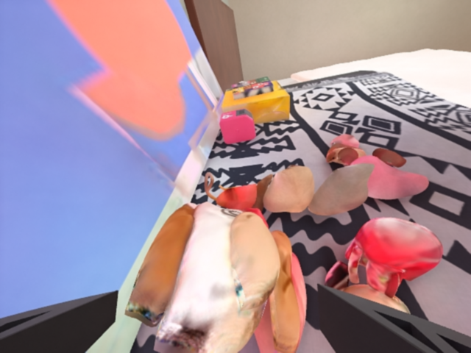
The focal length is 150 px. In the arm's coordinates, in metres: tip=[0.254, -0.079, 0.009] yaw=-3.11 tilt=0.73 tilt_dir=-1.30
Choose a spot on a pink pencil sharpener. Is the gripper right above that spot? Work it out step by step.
Pink pencil sharpener: at (244, 130)
Going straight down, the gripper lands at: (231, 314)
Offset right in the picture ≈ 0.010 m
Offset up in the picture ≈ 0.325 m
Picture right, in the arm's axes = (cos(yaw), sin(yaw)) = (cos(-3.11), sin(-3.11)) = (-1.000, -0.032)
Picture up, in the arm's axes = (-sin(yaw), cos(yaw)) = (0.032, -1.000)
Move = offset right × picture right + offset up × picture up = 0.010 × (-1.000, -0.032) + 0.325 × (0.032, -1.000) = (0.000, -0.325) m
Target = tip + move = (0.254, -0.079) + (0.000, -0.325) = (0.254, -0.404) m
Length of the move = √(0.000² + (-0.325)²) = 0.325 m
Lined up (within 0.02 m)? 0.325 ≥ 0.02, so no
